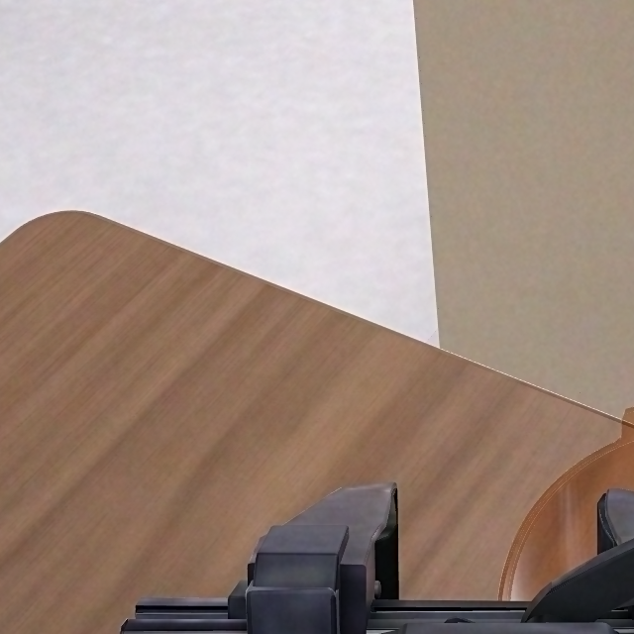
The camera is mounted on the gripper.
The range from the camera to the spot at (x=171, y=256) is 327 millimetres.
Aligning the TCP with the spot at (x=171, y=256) requires a shift to the left.
From the fingertips, the distance to the spot at (x=493, y=525) comes to 60 millimetres.
